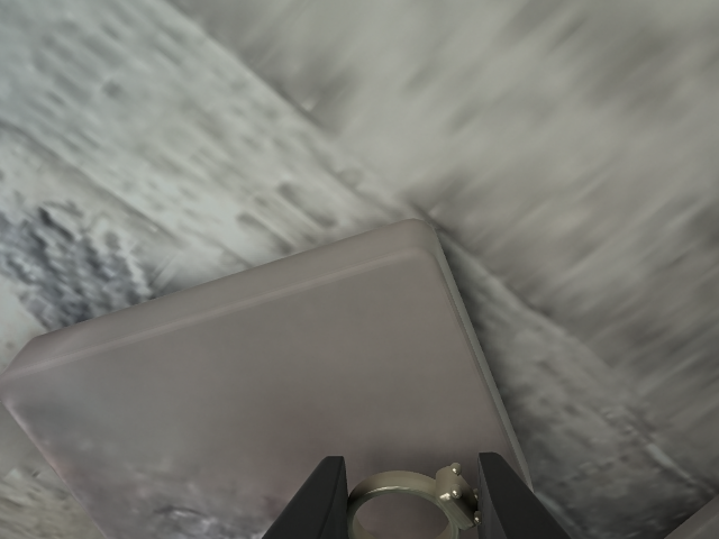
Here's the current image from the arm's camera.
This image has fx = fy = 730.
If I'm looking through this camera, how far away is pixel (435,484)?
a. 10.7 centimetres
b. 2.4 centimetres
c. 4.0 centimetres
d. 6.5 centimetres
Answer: a
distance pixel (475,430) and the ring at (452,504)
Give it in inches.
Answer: 0.8 inches
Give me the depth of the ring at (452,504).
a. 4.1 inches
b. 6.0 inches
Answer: a
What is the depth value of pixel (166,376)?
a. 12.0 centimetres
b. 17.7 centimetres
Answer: a
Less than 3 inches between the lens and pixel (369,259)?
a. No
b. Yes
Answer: a
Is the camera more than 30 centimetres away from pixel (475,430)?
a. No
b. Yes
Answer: a
